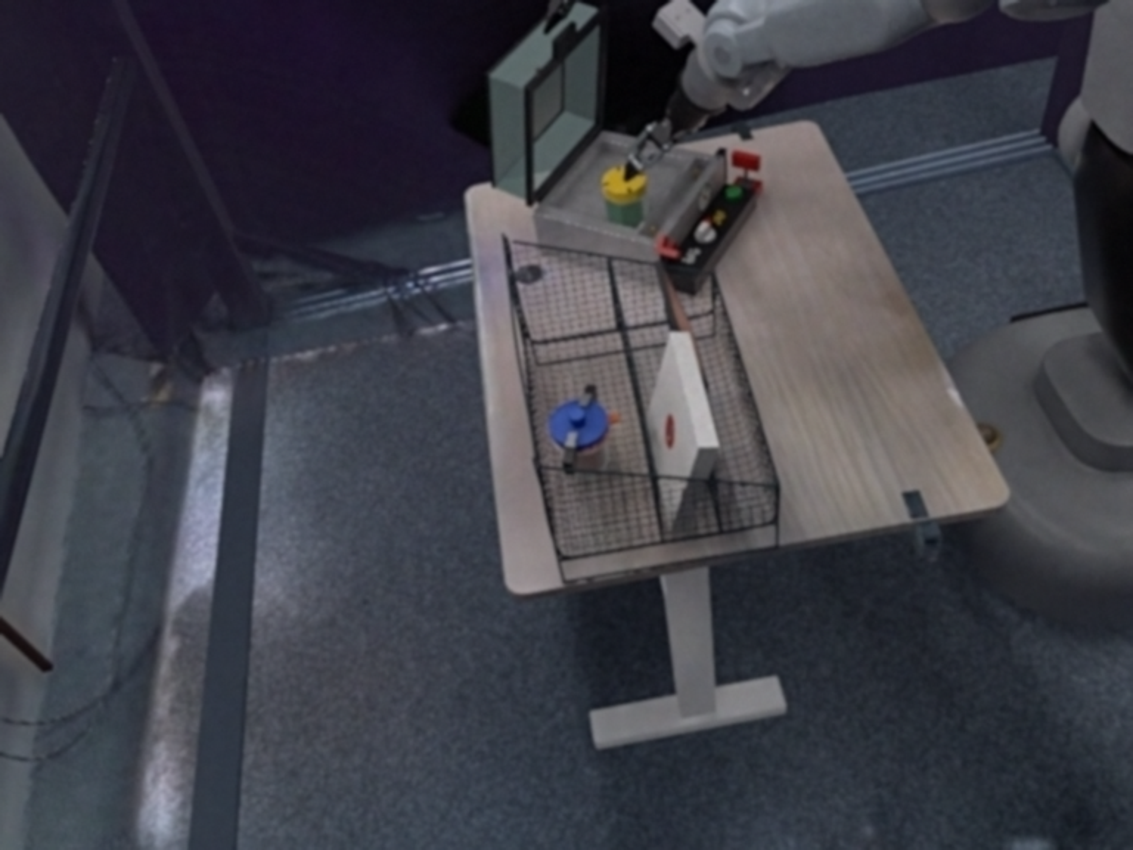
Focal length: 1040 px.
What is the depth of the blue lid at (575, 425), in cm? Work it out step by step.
Real size ≈ 7.1 cm
Endpoints: (548, 425), (609, 425)
Size in pixels = 609 - 548 = 61 px
Distance from the camera = focal length * real size / size in pixels = 1040 * 7.1 / 61 = 121.0 cm
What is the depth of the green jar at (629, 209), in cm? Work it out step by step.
Real size ≈ 6.1 cm
Endpoints: (606, 213), (648, 207)
Size in pixels = sqrt((648 - 606)^2 + (213 - 207)^2) = 42 px
Distance from the camera = focal length * real size / size in pixels = 1040 * 6.1 / 42 = 151.0 cm
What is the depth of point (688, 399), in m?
1.104
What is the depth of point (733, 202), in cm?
154.9
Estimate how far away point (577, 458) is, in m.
1.196
